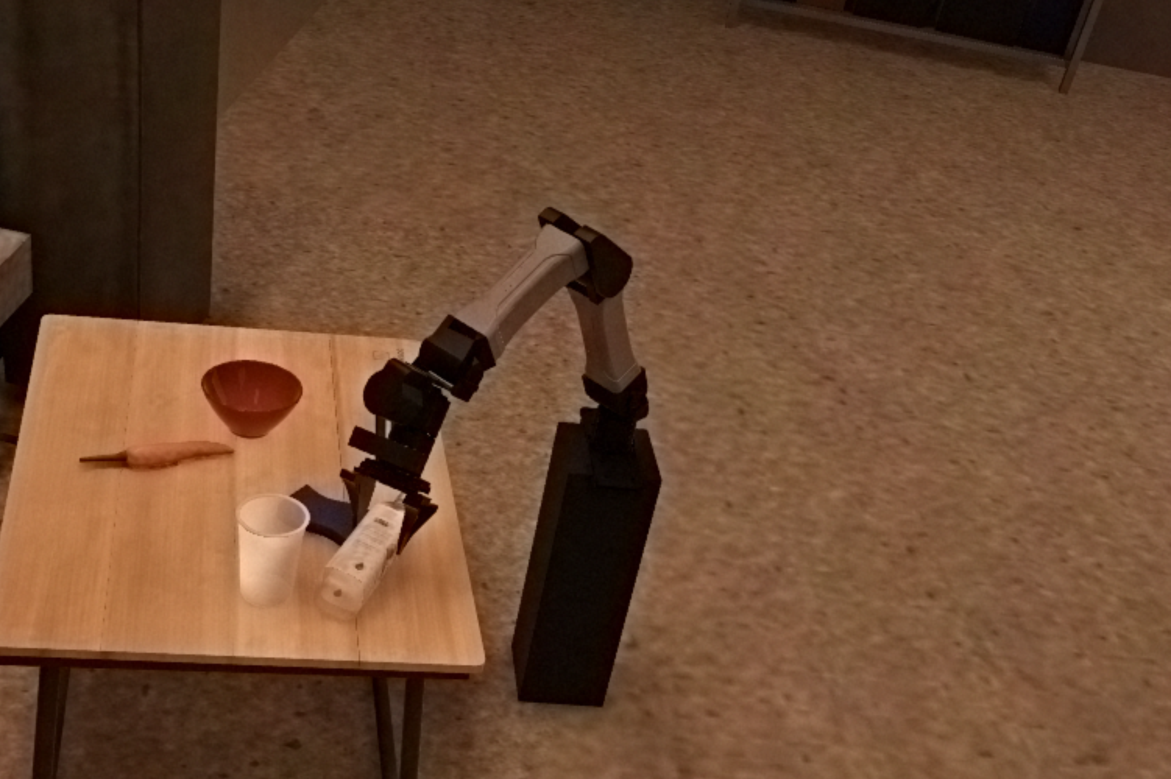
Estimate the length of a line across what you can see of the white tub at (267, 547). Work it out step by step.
True size ~ 13.9 cm
Edge pixels: (272, 494), (272, 607)
Size in pixels = 607 - 494 = 113 px
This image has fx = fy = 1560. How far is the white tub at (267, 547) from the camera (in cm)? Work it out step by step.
Distance = focal length * true size / size in pixels = 1560 * 13.9 / 113 = 191.9 cm
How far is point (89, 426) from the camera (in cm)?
219.2
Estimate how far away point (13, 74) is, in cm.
260.4
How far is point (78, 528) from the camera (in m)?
2.000
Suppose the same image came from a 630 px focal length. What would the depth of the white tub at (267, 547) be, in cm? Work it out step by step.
Distance = focal length * true size / size in pixels = 630 * 13.9 / 113 = 77.5 cm
